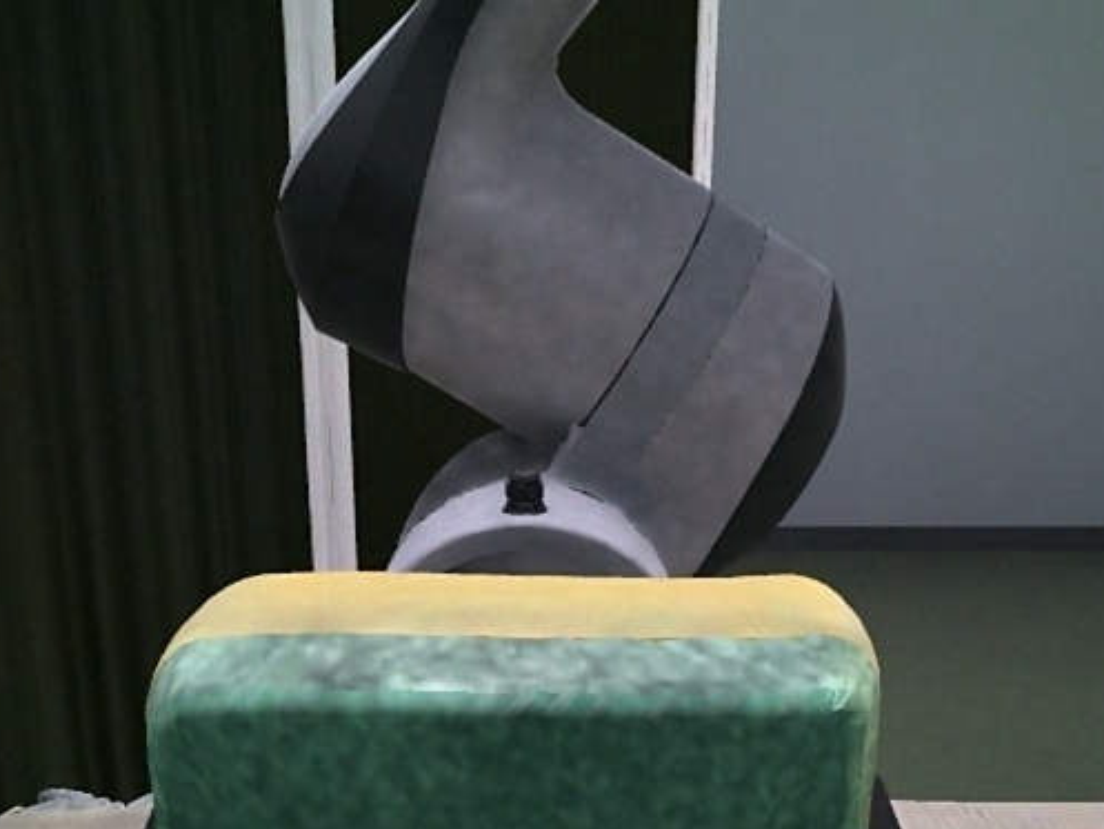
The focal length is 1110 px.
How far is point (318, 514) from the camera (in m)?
1.225
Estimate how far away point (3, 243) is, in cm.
71.9
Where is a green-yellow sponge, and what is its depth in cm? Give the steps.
Location: (700, 730)
Edge pixels: (155, 818), (868, 818)
Span in the image = 868 - 155 = 713 px
Physical span ≈ 6.2 cm
Depth = focal length * physical span / span in the image = 1110 * 6.2 / 713 = 9.7 cm
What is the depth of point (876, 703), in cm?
10.2
